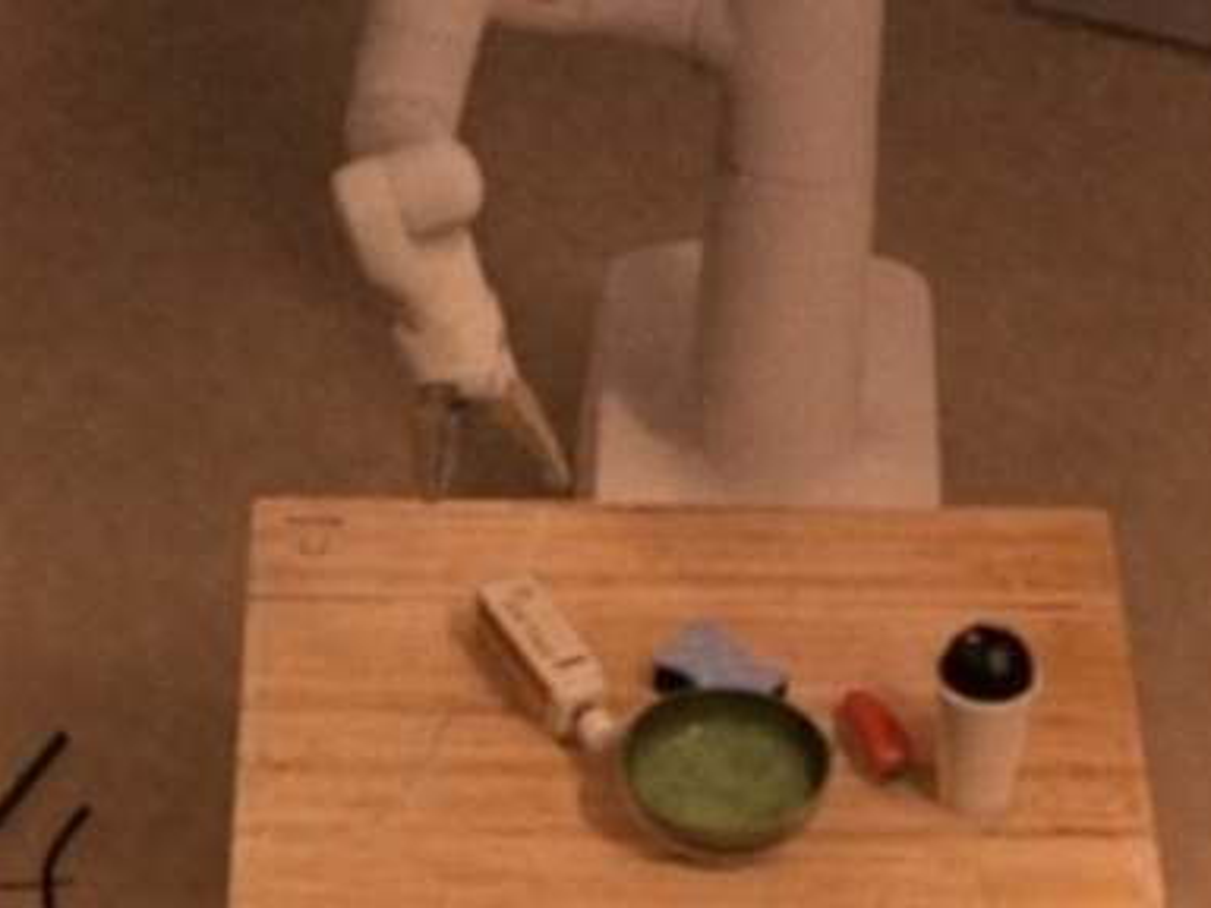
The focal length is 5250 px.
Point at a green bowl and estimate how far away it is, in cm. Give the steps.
Location: (679, 780)
Opposite edges: (618, 772), (832, 772)
Size in pixels = 832 - 618 = 214 px
Real size ≈ 18.7 cm
Distance from the camera = focal length * real size / size in pixels = 5250 * 18.7 / 214 = 458.8 cm
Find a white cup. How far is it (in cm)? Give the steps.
Location: (976, 751)
Opposite edges: (936, 734), (1021, 743)
Size in pixels = sqrt((1021 - 936)^2 + (743 - 734)^2) = 85 px
Real size ≈ 7.4 cm
Distance from the camera = focal length * real size / size in pixels = 5250 * 7.4 / 85 = 457.1 cm
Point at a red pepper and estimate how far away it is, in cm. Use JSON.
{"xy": [865, 720], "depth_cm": 465.7}
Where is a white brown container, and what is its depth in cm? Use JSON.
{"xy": [528, 616], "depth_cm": 471.8}
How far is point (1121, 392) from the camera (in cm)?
586.6
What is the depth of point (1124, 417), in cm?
583.0
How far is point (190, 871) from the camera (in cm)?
520.2
